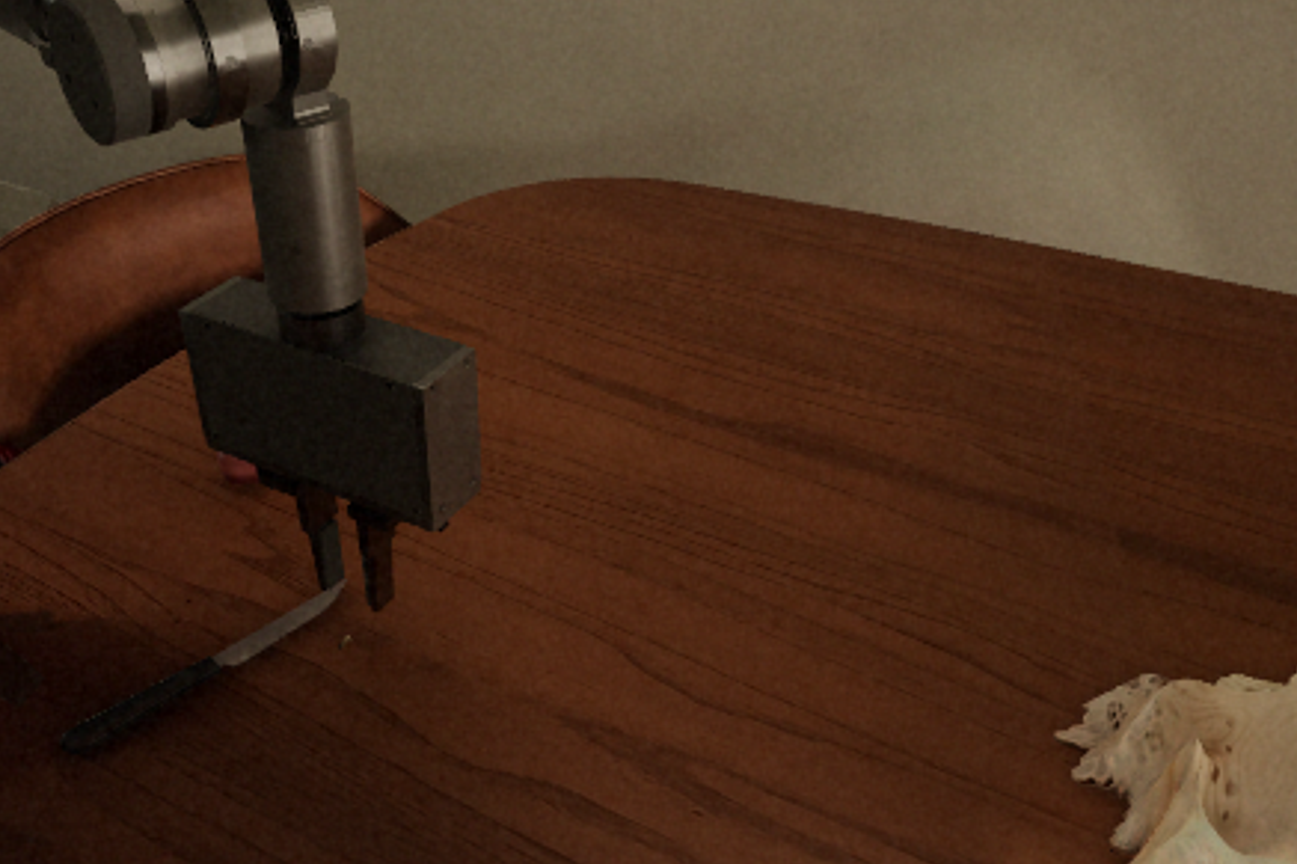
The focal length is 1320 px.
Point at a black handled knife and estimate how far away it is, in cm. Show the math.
Location: (75, 737)
Edges: (62, 748), (332, 602)
Apparent span = sqrt((332 - 62)^2 + (748 - 602)^2) = 307 px
Physical span ≈ 17.5 cm
Distance = focal length * physical span / apparent span = 1320 * 17.5 / 307 = 75.2 cm
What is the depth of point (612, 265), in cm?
113.3
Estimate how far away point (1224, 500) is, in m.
0.85
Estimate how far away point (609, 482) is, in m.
0.88
